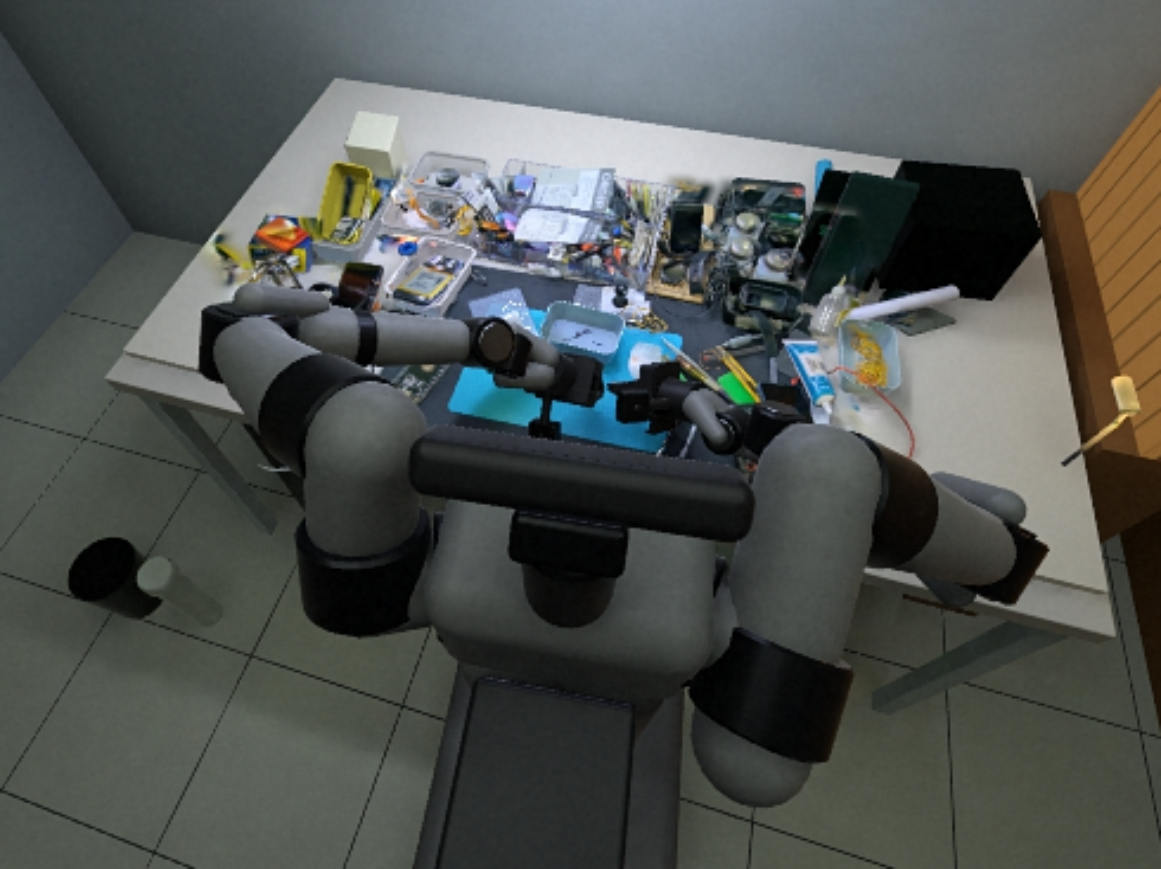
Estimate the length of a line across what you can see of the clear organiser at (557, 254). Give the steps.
Physical size ≈ 34.4 cm
Opposite edges: (471, 220), (653, 257)
Apparent size = √((653 − 471)² + (257 − 220)²) = 186 px
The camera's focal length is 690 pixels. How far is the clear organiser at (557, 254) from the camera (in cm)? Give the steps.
Distance from the camera = focal length × physical size ÷ apparent size = 690 × 34.4 ÷ 186 = 127.6 cm
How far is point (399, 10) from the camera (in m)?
1.521
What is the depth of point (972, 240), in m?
1.124
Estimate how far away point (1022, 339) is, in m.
1.170
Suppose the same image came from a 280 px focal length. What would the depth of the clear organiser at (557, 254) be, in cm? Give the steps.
Distance from the camera = focal length × physical size ÷ apparent size = 280 × 34.4 ÷ 186 = 51.8 cm
